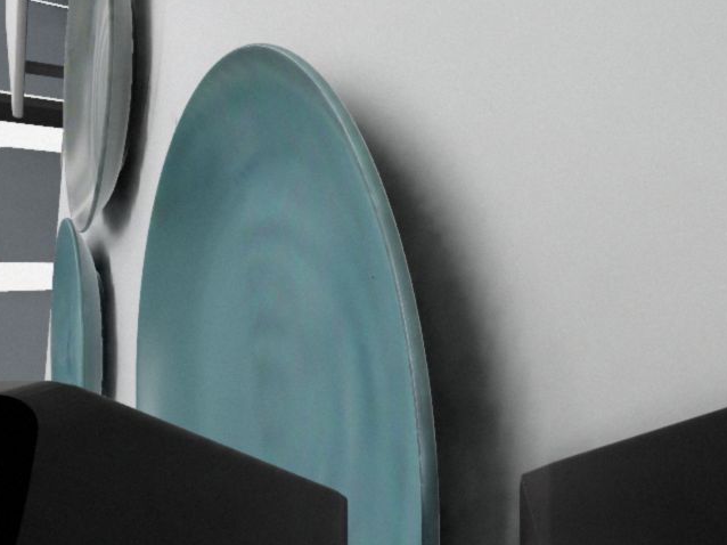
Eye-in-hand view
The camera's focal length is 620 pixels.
Report the depth value at the grey plate near (113, 22).

29.6 cm

Camera distance of the teal plate near (74, 320)?

50.7 cm

Tell me how far into the scene the surface at (713, 351) sits, measured from the camera.

7.0 cm

Give the depth of the surface at (537, 204) relative to the camera.

9.3 cm

